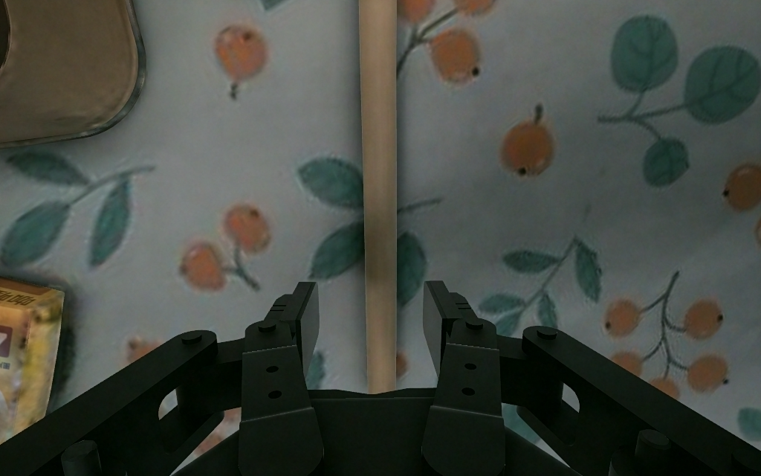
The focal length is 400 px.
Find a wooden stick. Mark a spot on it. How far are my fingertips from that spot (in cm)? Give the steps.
Where the fingertips would meet: at (371, 309), depth ≈ 15.5 cm
Wooden stick: at (377, 323), depth ≈ 19.4 cm
Forward = object depth - fingertip depth = 19.4 - 15.5 = 3.9 cm
Right of the fingertips ≈ 0.2 cm
Down from the fingertips ≈ 1.4 cm
Distance = √(forward² + right² + down²) = √(3.9² + 0.2² + 1.4²) = 4.1 cm
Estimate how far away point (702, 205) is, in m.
0.200
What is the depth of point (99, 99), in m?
0.165
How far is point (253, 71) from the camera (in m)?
0.180
